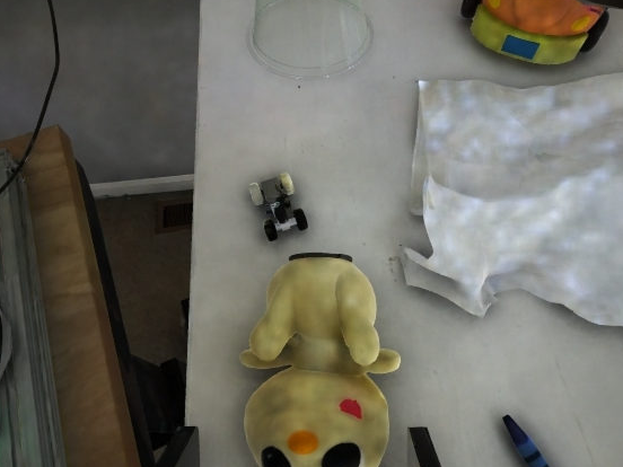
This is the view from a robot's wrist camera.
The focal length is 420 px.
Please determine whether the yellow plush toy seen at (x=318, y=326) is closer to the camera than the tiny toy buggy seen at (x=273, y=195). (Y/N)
Y

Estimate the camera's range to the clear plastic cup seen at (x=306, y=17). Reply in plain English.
Approximately 261 millimeters.

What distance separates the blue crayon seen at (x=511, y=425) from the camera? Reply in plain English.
Roughly 185 millimeters from the viewpoint.

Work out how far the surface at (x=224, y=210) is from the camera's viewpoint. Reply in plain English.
251 millimeters.

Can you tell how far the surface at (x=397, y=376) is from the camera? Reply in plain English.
204 millimeters or so.

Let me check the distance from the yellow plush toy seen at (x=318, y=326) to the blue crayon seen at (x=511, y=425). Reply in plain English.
About 101 millimeters, straight-line.

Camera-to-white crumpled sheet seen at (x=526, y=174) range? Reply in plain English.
It's roughly 241 millimeters from the lens.

